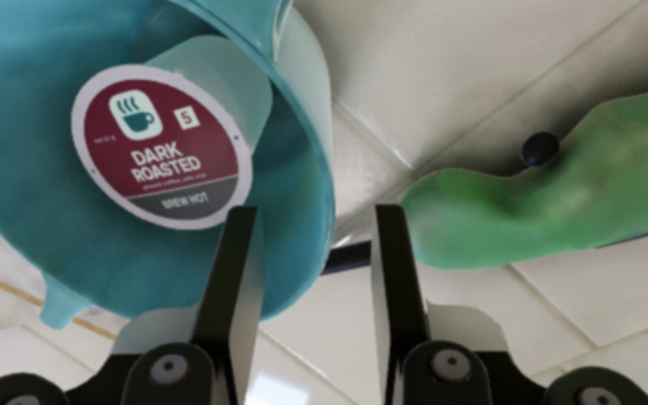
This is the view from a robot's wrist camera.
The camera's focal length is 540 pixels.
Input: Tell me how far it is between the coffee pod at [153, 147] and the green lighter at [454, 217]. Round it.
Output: Estimated: 0.09 m.
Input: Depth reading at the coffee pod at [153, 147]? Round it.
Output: Around 0.14 m.
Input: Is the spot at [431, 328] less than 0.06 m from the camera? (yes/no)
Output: no
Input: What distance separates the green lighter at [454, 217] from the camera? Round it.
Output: About 0.17 m from the camera.
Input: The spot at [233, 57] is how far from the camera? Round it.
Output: Estimated at 0.15 m.
